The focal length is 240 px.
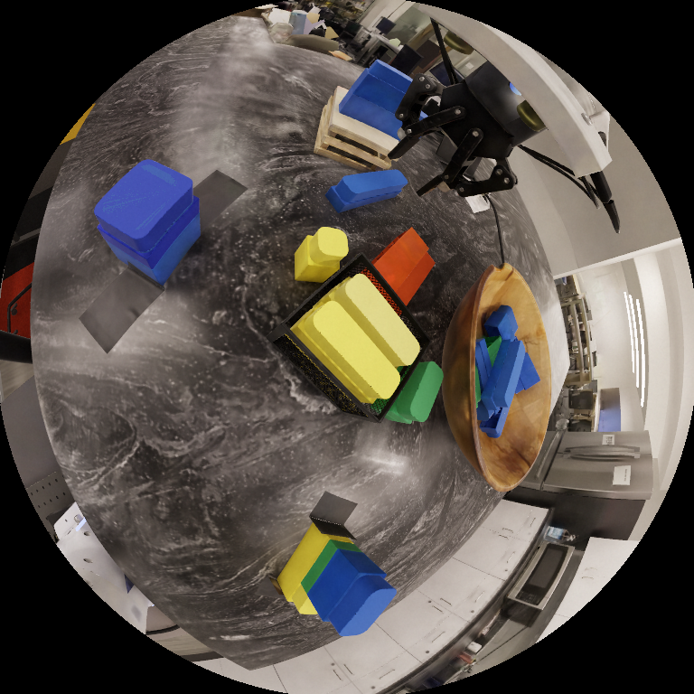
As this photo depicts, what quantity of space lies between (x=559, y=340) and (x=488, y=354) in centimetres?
88.1

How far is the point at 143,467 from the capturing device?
0.138 metres

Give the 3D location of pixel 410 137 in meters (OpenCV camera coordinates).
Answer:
(0.064, -0.211, 0.174)

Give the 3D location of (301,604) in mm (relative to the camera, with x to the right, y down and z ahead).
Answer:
(-42, 238, 130)

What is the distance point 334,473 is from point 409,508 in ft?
0.453

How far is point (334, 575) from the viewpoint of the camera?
0.136 meters

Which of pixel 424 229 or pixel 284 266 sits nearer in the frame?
pixel 284 266

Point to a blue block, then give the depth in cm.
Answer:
(343, 579), 12.7 cm

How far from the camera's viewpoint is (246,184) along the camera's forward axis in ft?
0.700

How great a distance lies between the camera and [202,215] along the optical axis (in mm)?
188

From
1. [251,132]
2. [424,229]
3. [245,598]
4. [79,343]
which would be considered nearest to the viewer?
[79,343]

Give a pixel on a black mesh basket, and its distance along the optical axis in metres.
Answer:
[368,414], 0.187 metres

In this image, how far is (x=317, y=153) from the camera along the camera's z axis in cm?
26.2

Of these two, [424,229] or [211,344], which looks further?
[424,229]

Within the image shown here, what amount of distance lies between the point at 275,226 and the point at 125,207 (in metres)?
0.156

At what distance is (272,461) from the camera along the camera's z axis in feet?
0.652

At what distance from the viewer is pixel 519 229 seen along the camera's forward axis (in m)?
0.684

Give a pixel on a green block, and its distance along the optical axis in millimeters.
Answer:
[332, 545], 165 millimeters

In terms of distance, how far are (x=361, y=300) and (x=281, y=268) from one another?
3.64 inches

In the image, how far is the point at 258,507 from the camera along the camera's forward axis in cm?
18.4
